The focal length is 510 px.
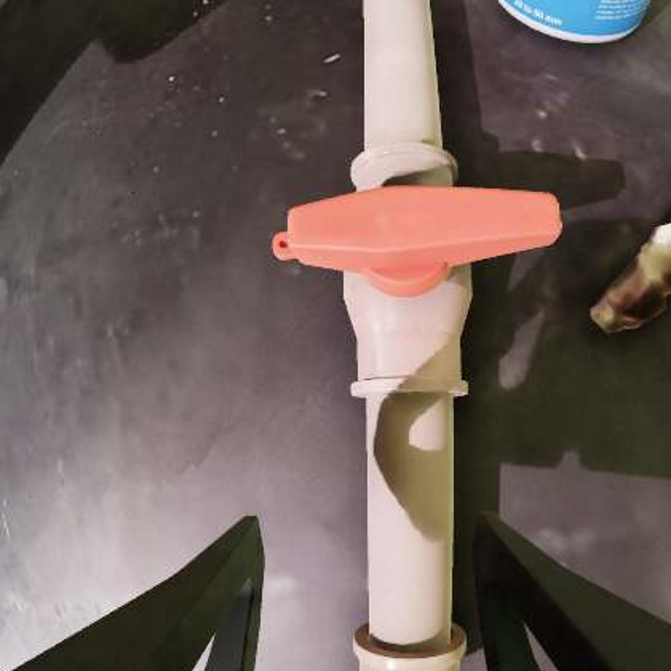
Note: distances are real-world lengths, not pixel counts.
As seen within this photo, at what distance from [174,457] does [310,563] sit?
66 mm

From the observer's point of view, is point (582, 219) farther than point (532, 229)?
Yes

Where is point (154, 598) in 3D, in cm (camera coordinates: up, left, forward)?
(-3.8, 2.8, 6.5)

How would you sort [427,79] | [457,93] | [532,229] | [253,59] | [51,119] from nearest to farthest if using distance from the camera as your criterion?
[532,229] → [427,79] → [457,93] → [253,59] → [51,119]

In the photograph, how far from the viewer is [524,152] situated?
0.18 m

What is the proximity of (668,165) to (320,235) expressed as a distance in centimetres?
15.1

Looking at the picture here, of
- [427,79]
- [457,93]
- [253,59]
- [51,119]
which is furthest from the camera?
[51,119]

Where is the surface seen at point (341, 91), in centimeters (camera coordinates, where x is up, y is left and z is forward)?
(10.3, -0.1, 20.1)

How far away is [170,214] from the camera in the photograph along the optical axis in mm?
206

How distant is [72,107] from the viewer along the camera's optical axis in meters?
0.23

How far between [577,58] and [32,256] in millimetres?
262

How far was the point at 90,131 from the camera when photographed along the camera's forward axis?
0.23 metres

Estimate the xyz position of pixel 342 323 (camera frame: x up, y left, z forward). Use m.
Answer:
(0.004, -0.003, 0.182)

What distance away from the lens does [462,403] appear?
169mm

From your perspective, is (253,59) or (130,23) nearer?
(253,59)

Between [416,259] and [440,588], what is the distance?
0.09m

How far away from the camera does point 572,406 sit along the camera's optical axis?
16.1cm

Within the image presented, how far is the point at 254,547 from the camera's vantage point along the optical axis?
102mm

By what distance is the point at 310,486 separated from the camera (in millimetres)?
175

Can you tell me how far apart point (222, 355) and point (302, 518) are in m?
0.07

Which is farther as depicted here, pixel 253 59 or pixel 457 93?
pixel 253 59

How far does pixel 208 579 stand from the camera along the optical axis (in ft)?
0.24

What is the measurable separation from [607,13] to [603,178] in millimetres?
73
